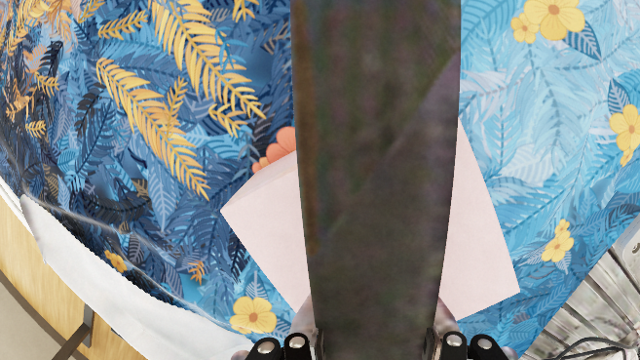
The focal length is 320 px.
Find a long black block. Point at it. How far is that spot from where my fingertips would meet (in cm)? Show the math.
Where the fingertips would meet: at (372, 300), depth ≈ 15.2 cm
Long black block: at (383, 54), depth ≈ 8.6 cm
Ahead = object depth − fingertip depth = 8.6 − 15.2 = -6.6 cm
Right of the fingertips ≈ 0.1 cm
Down from the fingertips ≈ -9.5 cm
Straight-line distance = √(ahead² + right² + down²) = √((-6.6)² + 0.1² + (-9.5)²) = 11.6 cm
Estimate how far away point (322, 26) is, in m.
0.08
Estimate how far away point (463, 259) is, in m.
0.18
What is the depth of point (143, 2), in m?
0.20
